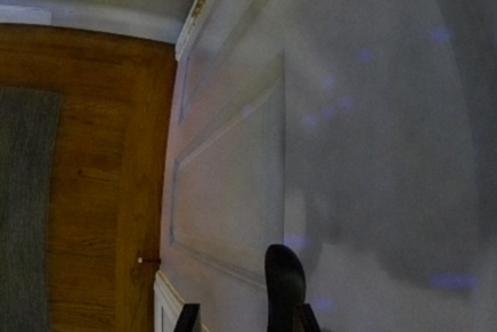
### Moving forward 0.09 m along where it's aimed, does the hand stay short of point 293,8? Answer yes or no.
Yes.

### Would you say the end effector should go up or down, in its camera view, to point directly at point 293,8? Tell me briefly.
It has to go up to point at point 293,8.

### What's the horizontal offset of point 422,41 from the tool tip in this view? (Unit: m) Tell me briefly.
Around 0.099 m right.

### Point 422,41 — how far ahead of the fingertips along the approach axis? (Unit: m) Tell me briefly.
Close to 0.011 m.

